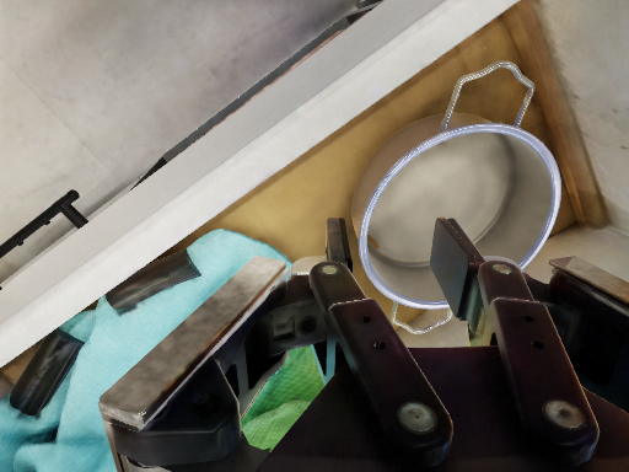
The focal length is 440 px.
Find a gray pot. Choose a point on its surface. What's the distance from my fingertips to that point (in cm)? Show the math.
Where the fingertips would meet: at (388, 237), depth ≈ 17.3 cm
Gray pot: at (393, 193), depth ≈ 22.7 cm
Ahead = object depth − fingertip depth = 22.7 − 17.3 = 5.4 cm
Right of the fingertips ≈ 1.2 cm
Down from the fingertips ≈ -2.2 cm
Distance = √(ahead² + right² + down²) = √(5.4² + 1.2² + (-2.2)²) = 6.0 cm
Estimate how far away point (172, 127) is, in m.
0.673
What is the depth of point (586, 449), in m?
0.072
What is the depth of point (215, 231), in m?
0.219
